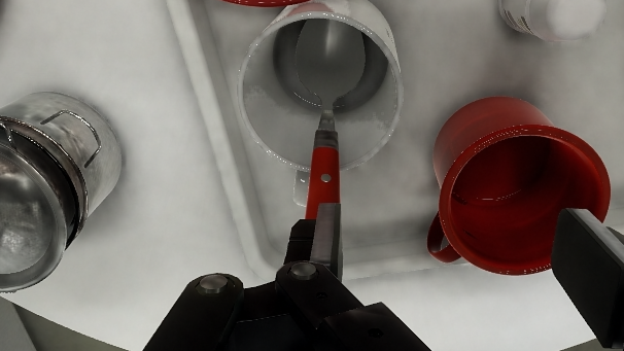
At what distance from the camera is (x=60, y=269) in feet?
1.472

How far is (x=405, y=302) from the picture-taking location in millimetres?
437

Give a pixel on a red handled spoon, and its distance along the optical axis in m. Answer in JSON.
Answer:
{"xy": [336, 71], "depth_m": 0.327}

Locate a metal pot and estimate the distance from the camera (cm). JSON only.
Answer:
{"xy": [59, 117], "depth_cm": 35.0}

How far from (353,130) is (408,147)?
0.069 meters

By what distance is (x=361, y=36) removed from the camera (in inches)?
12.89

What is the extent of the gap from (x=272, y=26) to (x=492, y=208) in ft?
0.688

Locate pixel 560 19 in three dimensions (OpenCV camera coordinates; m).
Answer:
(0.121, -0.076, 0.263)

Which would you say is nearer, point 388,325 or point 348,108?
point 388,325

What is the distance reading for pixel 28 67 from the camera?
379 millimetres

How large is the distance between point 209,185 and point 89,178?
8.7cm

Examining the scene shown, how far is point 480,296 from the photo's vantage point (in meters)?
0.429

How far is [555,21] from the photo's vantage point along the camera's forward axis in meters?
0.264

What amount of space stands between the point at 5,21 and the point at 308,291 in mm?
347

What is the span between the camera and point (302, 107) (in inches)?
14.00

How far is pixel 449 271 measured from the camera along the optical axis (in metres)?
0.421

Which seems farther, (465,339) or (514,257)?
(465,339)

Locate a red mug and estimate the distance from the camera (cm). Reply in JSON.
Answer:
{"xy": [481, 214], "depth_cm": 36.8}

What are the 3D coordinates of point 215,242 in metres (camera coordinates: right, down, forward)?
(-0.074, 0.052, 0.427)

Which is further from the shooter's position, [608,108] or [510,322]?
[510,322]
